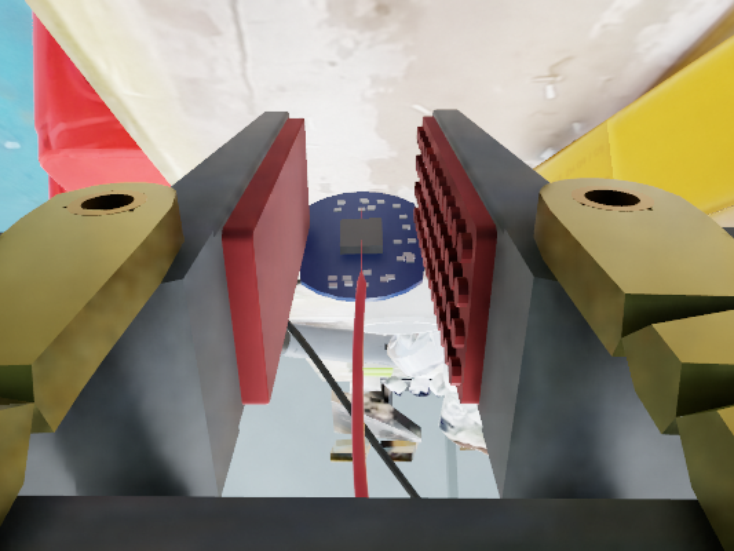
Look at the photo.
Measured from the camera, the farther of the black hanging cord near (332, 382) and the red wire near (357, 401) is the black hanging cord.
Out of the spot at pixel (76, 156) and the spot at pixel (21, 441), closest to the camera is the spot at pixel (21, 441).
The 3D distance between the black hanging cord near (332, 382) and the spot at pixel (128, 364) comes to 308mm.
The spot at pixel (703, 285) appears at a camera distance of 32mm.
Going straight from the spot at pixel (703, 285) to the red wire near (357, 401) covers 54mm.
